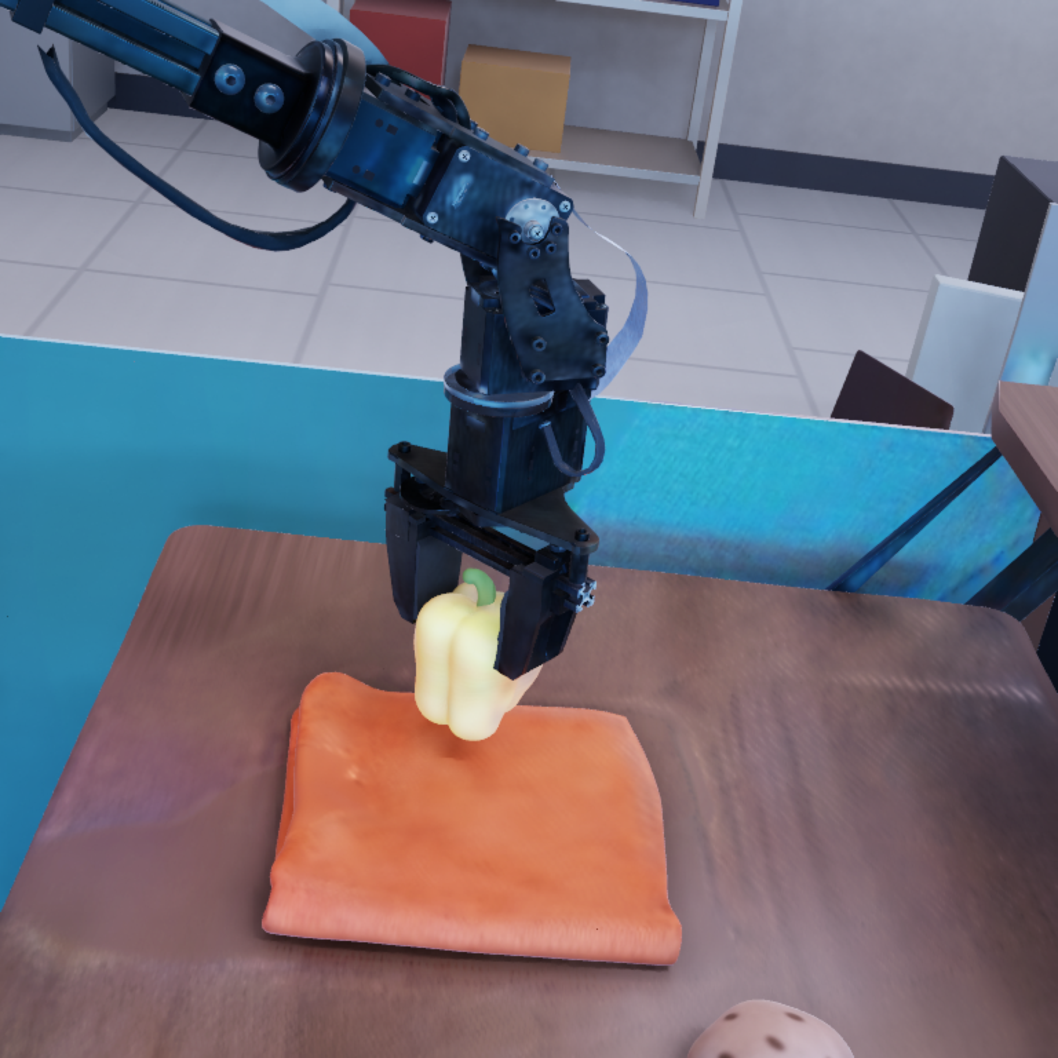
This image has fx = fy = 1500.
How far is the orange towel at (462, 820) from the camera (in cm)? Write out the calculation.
Actual size ≈ 14.8 cm
Opposite edges: (283, 801), (665, 843)
Size in pixels = sqrt((665 - 283)^2 + (843 - 801)^2) = 384 px
Distance from the camera = focal length * actual size / size in pixels = 1500 * 14.8 / 384 = 57.8 cm
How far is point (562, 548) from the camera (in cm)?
54.4
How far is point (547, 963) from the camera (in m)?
0.536
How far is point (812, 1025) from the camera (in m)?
0.483
